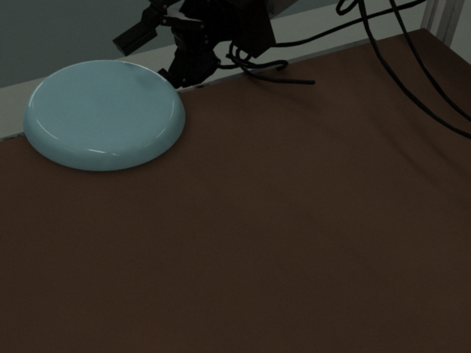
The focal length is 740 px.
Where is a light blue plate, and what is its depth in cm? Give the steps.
Position in the image: (139, 121)
Endpoints: (23, 115), (185, 115)
Size in the image = 185 - 23 = 162 px
True size ~ 17.8 cm
Depth = focal length * true size / size in the image = 740 * 17.8 / 162 = 81.3 cm
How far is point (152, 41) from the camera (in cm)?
227.1
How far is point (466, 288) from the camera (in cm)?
71.1
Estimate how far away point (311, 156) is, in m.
0.831
